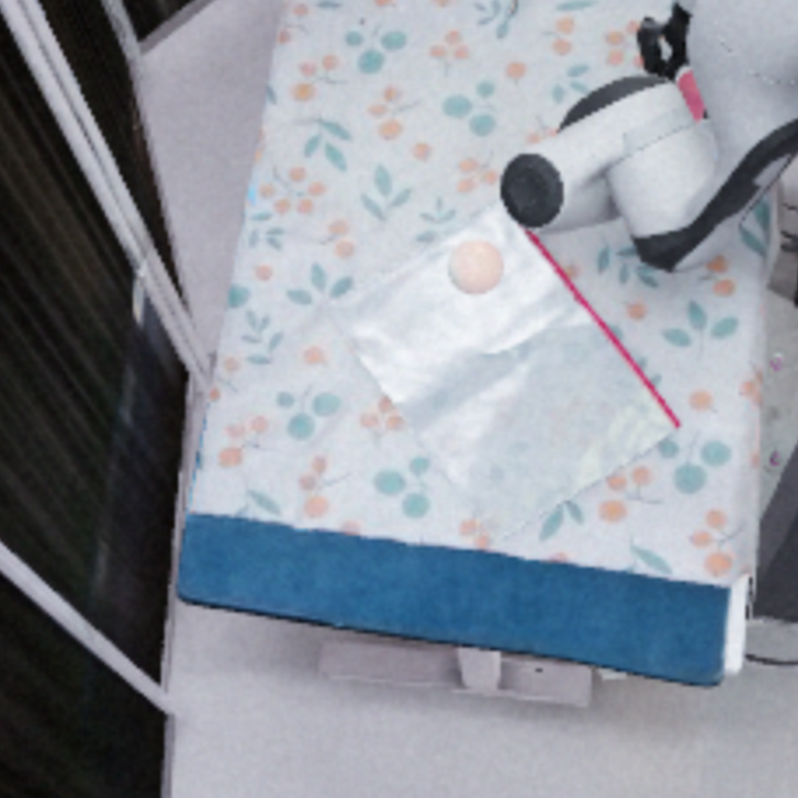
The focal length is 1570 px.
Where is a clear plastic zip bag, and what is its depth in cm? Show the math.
Pixel: (523, 442)
Edge pixels: (420, 249), (587, 486)
Size in the image = √((587 - 420)² + (486 - 249)²) = 290 px
Actual size ≈ 33.8 cm
Depth = focal length × actual size / size in the image = 1570 × 33.8 / 290 = 183.0 cm
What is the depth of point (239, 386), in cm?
178.1
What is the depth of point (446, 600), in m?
1.667
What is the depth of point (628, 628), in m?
1.628
